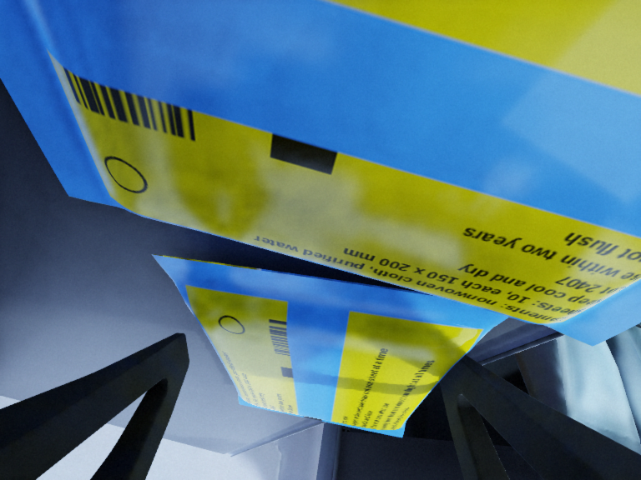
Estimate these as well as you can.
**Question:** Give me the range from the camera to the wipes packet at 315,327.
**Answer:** approx. 8.5 cm

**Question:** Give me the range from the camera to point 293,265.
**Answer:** approx. 8.8 cm

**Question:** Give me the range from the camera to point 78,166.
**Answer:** approx. 6.4 cm

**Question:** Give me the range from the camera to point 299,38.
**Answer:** approx. 3.4 cm

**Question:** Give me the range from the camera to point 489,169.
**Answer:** approx. 4.1 cm

